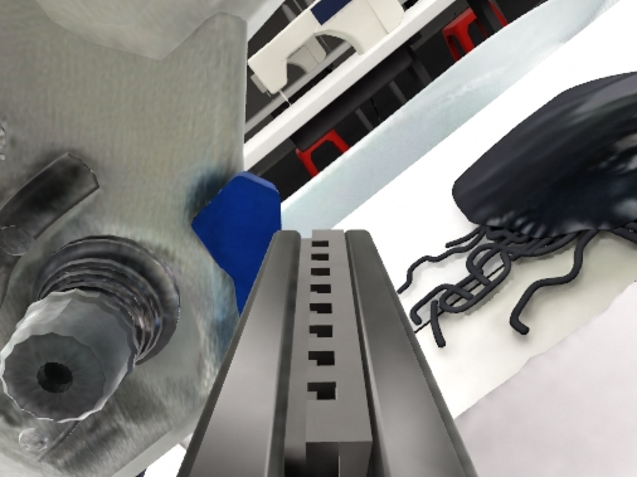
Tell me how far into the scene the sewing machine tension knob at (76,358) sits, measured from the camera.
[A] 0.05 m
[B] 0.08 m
B
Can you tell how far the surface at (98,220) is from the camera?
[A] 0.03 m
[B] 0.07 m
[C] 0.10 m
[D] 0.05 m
C
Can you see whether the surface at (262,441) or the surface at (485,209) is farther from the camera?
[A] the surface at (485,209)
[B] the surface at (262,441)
A
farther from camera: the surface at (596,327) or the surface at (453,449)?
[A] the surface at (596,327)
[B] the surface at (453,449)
A
